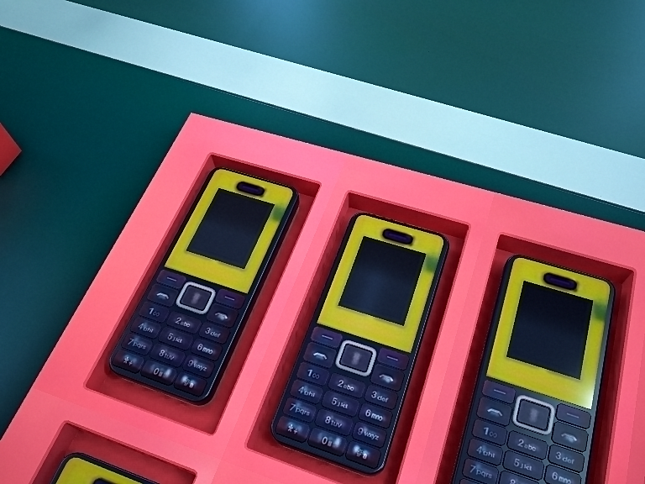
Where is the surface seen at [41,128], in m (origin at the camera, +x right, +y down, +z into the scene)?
(-0.168, -0.068, 0.372)

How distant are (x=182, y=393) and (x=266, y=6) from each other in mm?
272

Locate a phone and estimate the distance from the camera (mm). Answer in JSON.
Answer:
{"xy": [553, 356], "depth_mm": 262}

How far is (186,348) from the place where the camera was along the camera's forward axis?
0.889ft

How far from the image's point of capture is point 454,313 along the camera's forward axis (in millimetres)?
273

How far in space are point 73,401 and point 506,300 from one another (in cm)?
19.1

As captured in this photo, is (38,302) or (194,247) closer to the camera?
(194,247)

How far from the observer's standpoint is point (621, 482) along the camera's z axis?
23.7 cm

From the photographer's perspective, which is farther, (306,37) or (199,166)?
(306,37)

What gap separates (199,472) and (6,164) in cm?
21.9

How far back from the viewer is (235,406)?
258 mm

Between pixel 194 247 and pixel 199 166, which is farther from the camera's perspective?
pixel 199 166

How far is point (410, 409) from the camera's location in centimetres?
26.9

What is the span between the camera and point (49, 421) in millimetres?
258

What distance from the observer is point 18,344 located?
30.6 centimetres

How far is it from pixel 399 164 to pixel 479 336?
0.112 m

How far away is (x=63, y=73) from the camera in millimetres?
393

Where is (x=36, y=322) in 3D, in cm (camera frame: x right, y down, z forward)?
(-14.3, 4.0, 31.2)
